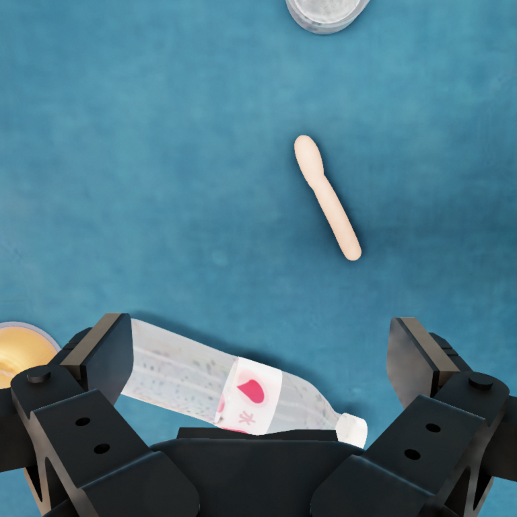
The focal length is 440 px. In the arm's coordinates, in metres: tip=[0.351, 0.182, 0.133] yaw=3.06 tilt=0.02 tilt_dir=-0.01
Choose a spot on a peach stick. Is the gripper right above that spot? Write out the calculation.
Peach stick: at (311, 152)
Spot straight below the gripper: (267, 217)
Error right in the image ≈ 0.033 m
Error up in the image ≈ 0.054 m
Image right, in the arm's axes = (cos(yaw), sin(yaw)) = (cos(3.06), sin(3.06)) = (-0.997, 0.082)
Image up, in the arm's axes = (-sin(yaw), cos(yaw)) = (-0.082, -0.997)
Move = error right × image right + error up × image up = 0.033 × (-0.997, 0.082) + 0.054 × (-0.082, -0.997) = (-0.037, -0.051) m
Goal = tip + move = (0.351, 0.182) + (-0.037, -0.051) = (0.314, 0.131) m
Distance to move = √((-0.037)² + (-0.051)²) = 0.063 m
Lined up (within 0.02 m)? 0.063 ≥ 0.02, so no
